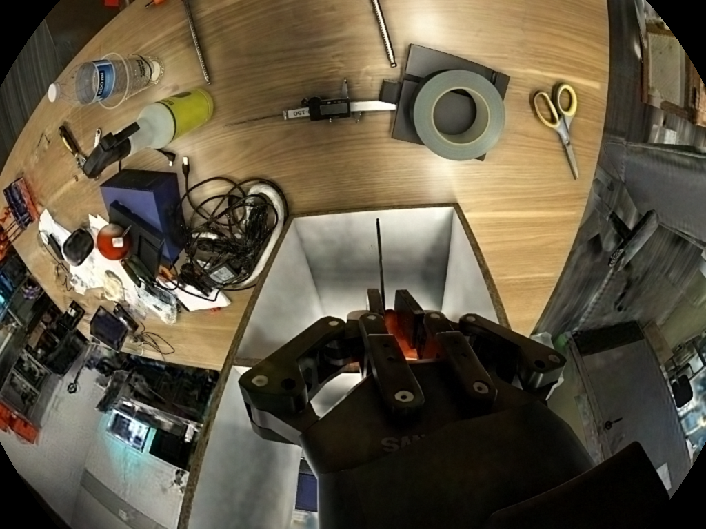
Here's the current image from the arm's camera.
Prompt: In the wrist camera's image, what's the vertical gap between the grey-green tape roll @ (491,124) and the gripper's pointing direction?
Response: To line the gripper up with the grey-green tape roll @ (491,124) in its own frame, it must move 0.165 m up.

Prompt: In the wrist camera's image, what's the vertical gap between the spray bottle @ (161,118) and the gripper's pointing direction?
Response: To line the gripper up with the spray bottle @ (161,118) in its own frame, it must move 0.181 m up.

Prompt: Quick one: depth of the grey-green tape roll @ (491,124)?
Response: Seen from the camera, the grey-green tape roll @ (491,124) lies at a depth of 0.295 m.

